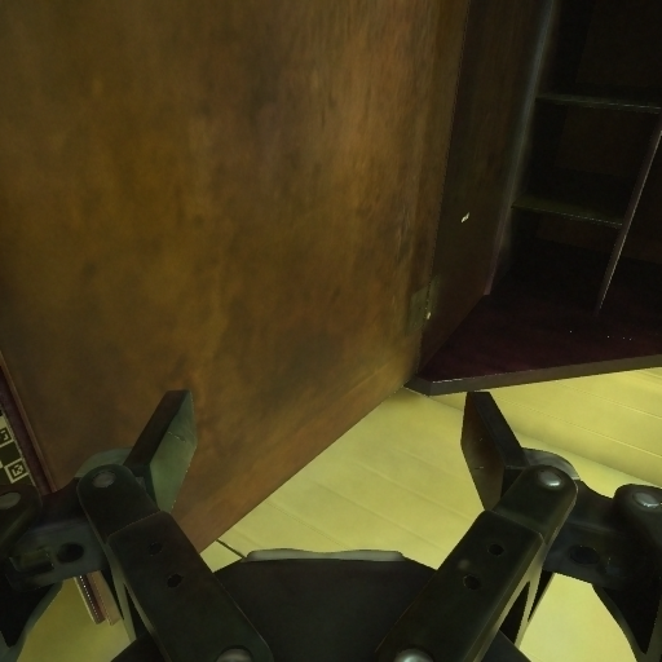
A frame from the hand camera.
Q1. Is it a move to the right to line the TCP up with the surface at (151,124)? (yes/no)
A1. no

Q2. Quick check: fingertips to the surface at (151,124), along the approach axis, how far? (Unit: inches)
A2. roughly 2.7 in

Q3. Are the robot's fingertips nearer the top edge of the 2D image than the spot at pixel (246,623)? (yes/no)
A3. yes

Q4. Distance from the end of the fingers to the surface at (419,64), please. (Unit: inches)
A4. roughly 10.0 in

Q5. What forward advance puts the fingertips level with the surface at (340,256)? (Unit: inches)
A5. roughly 7.0 in

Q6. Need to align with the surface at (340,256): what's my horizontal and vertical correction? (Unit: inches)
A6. right 0.3 in; up 0.1 in

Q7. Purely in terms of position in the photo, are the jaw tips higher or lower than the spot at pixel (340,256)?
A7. lower

